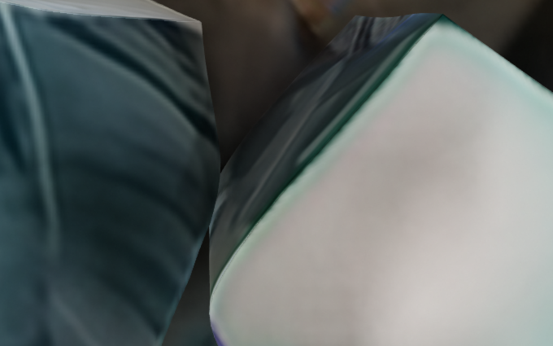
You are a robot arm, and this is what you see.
**Question:** How far from the camera would you say the spot at (369,151) is?
A. 280 millimeters
B. 172 millimeters
**Answer:** B. 172 millimeters

**Question:** What's the z-distance of the spot at (441,77) from the camera?
A. 168 millimeters
B. 504 millimeters
C. 97 millimeters
D. 291 millimeters
**Answer:** A. 168 millimeters

**Question:** Need depth of the spot at (470,173) from the camera.
A. 88 millimeters
B. 175 millimeters
**Answer:** B. 175 millimeters

